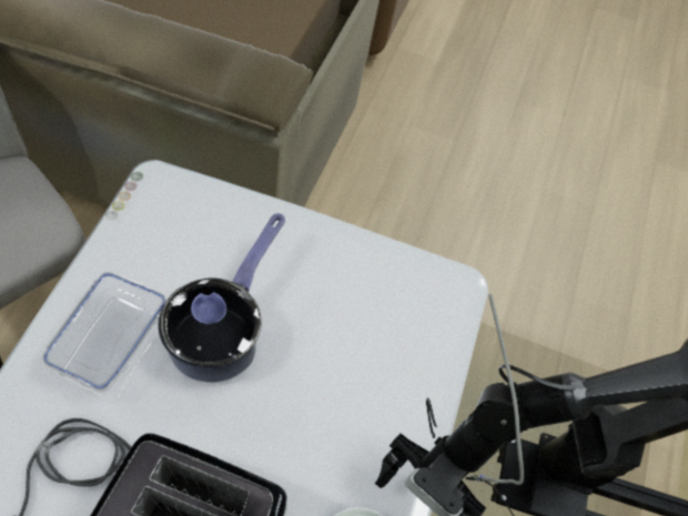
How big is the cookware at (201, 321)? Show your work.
Real size ≈ 16.9 cm
Endpoints: (160, 321), (261, 321)
Size in the image = 261 - 160 = 101 px
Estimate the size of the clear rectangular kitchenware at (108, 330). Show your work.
Real size ≈ 20.9 cm
Endpoints: (70, 384), (142, 284)
Size in the image = √((142 - 70)² + (384 - 284)²) = 123 px
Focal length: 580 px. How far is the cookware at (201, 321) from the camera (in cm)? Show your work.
Depth = focal length · real size / size in the image = 580 · 16.9 / 101 = 97.0 cm
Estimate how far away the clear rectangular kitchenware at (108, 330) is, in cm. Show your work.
Depth = focal length · real size / size in the image = 580 · 20.9 / 123 = 98.6 cm
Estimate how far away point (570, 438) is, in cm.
89.1
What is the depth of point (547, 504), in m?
0.941
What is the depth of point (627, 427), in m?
0.786
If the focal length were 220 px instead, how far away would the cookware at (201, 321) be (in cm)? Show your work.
Depth = focal length · real size / size in the image = 220 · 16.9 / 101 = 36.8 cm
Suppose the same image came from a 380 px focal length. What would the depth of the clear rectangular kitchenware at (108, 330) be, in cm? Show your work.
Depth = focal length · real size / size in the image = 380 · 20.9 / 123 = 64.6 cm
